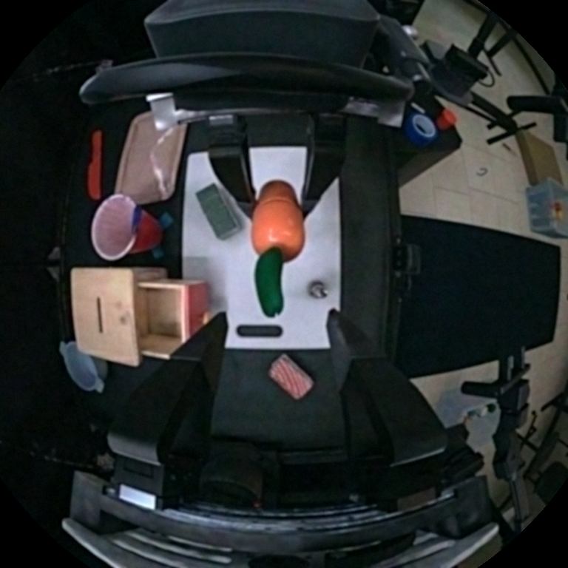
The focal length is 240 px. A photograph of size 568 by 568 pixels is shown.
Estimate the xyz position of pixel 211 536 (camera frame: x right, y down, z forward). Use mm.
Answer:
(-21, 73, 38)

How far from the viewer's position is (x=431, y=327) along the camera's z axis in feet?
3.846

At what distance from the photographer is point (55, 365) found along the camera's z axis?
361mm

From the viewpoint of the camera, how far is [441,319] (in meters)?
1.169

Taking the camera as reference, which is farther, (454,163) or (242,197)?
(454,163)

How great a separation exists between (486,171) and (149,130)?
1911 mm

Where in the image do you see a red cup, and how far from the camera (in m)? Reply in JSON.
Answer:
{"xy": [112, 214], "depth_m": 0.306}

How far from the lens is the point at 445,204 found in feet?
3.698

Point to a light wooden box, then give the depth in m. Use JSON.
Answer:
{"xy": [110, 320], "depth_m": 0.293}

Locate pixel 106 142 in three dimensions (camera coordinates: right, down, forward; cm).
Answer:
(-42.6, -33.9, 38.1)

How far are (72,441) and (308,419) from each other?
630 millimetres

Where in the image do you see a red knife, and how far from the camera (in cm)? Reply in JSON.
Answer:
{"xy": [93, 166], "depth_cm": 38.1}

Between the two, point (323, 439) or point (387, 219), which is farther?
point (323, 439)

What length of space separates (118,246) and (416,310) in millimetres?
1327

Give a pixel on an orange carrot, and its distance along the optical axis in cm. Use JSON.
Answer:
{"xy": [274, 217], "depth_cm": 15.0}

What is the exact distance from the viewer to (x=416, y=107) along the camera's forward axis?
1.815 ft

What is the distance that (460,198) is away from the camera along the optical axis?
112.3cm

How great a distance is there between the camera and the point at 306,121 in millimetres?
381

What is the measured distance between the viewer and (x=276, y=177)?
1.251 feet

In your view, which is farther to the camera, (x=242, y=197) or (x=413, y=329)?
(x=413, y=329)

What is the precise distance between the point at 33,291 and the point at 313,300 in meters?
0.612

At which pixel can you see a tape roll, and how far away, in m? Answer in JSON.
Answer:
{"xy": [424, 121], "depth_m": 0.534}
